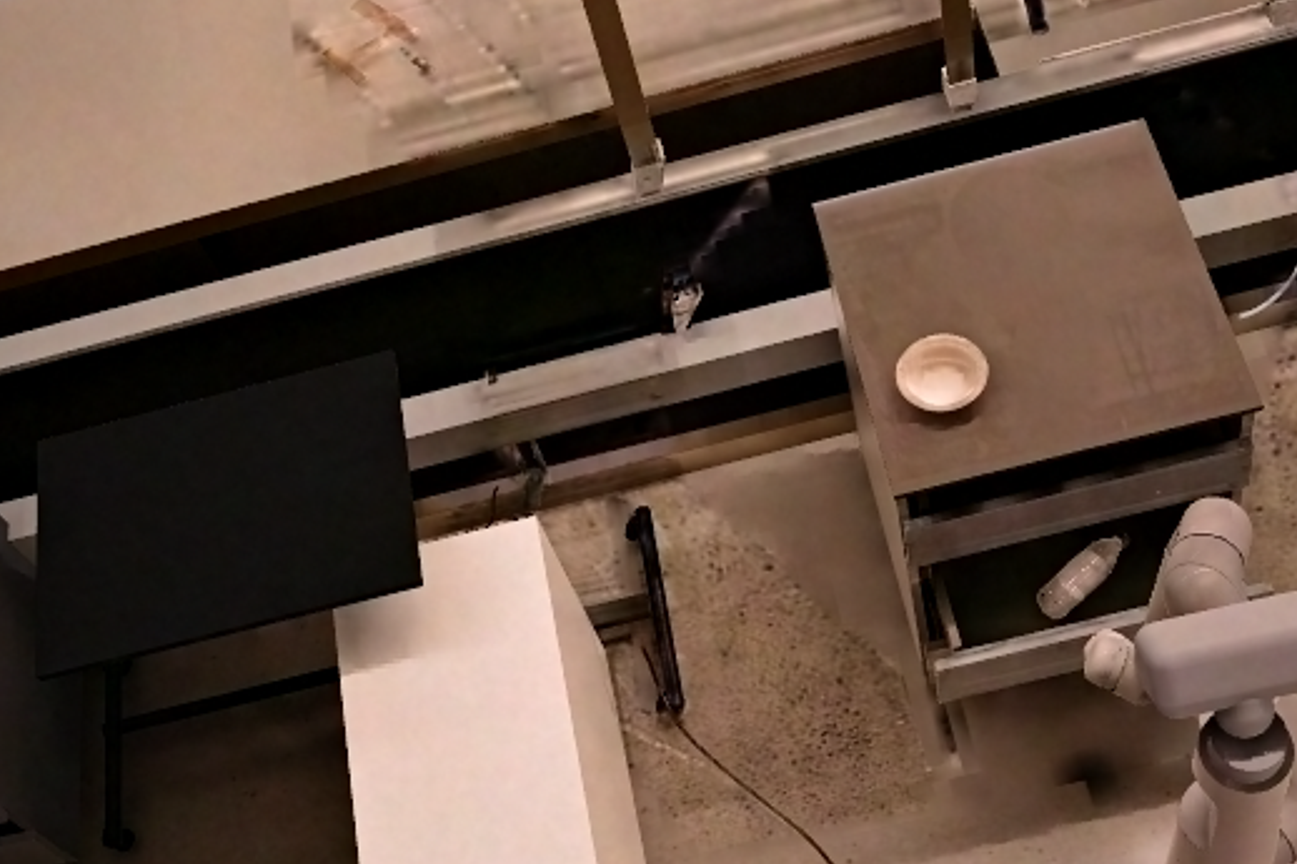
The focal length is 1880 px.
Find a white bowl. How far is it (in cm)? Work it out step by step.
Position in the image: (937, 366)
Opposite edges: (897, 373), (988, 373)
Span in the image = 988 - 897 = 91 px
True span ≈ 14.9 cm
Depth = focal length · true span / span in the image = 1880 · 14.9 / 91 = 307.8 cm
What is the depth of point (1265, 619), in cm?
226.9
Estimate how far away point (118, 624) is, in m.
3.31
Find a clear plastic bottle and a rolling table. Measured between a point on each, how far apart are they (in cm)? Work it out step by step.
Clear plastic bottle: pixel (1067, 594), depth ≈ 335.0 cm
Rolling table: pixel (304, 474), depth ≈ 339.2 cm
Gap in the image plane ≈ 138.2 cm
Depth gap = 339.2 - 335.0 = 4.2 cm
Distance = √(gap in the image plane² + depth gap²) = √(138.2² + 4.2²) = 138.3 cm
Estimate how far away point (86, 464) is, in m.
3.50
